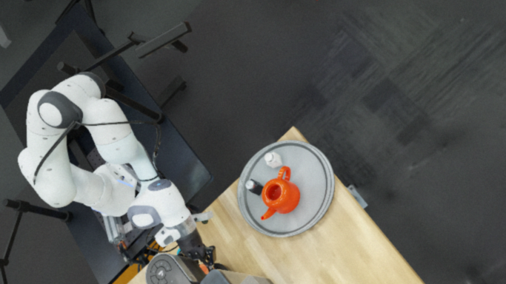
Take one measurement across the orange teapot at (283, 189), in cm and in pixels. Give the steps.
Physical span ≈ 12.0 cm
Opposite edges: (261, 196), (296, 186)
Span in pixels = √((296 − 261)² + (196 − 186)²) = 36 px
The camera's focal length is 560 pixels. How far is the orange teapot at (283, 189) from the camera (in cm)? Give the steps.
Depth = focal length × physical span / span in pixels = 560 × 12.0 / 36 = 186.7 cm
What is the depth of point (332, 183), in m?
1.750
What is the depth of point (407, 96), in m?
2.516
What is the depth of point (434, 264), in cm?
228.8
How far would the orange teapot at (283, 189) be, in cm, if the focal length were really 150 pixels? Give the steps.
Depth = focal length × physical span / span in pixels = 150 × 12.0 / 36 = 50.0 cm
